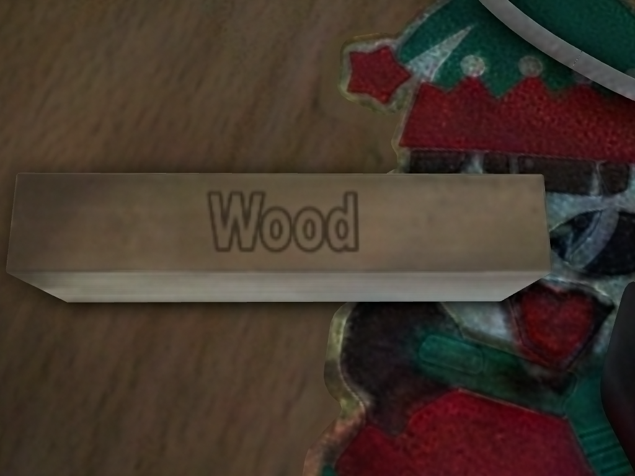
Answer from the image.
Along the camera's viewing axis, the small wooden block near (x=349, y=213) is 9.7 cm out.
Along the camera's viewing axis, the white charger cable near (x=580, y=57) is 12.3 cm out.
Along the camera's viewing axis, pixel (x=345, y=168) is 12.7 cm out.
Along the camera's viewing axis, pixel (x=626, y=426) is 8.9 cm out.
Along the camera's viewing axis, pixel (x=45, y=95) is 12.9 cm out.
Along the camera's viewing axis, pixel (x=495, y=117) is 13.0 cm out.
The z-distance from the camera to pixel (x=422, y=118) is 13.0 cm.
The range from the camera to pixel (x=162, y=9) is 13.4 cm.
